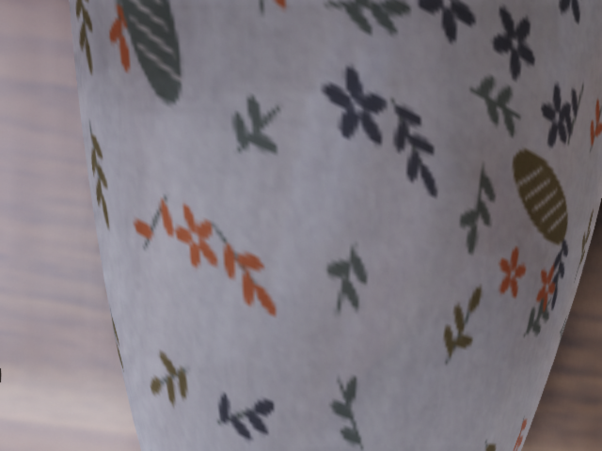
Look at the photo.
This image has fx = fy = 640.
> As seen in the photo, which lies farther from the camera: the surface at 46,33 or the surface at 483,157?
The surface at 46,33
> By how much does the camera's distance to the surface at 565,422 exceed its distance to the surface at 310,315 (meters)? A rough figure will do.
0.05 meters
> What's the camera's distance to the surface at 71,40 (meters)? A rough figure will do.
0.10 meters
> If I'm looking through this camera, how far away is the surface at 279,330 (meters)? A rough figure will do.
0.06 meters
